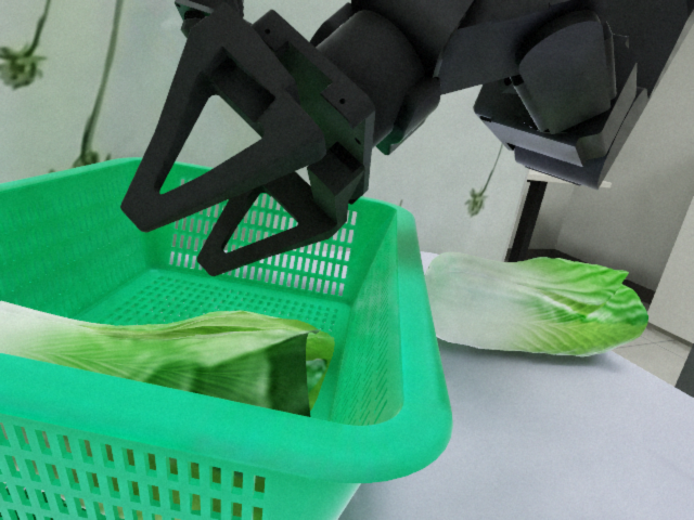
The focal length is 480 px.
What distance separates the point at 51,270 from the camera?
Its depth is about 316 mm.
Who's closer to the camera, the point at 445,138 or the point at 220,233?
The point at 220,233, I think.
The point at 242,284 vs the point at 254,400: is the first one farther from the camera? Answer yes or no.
yes
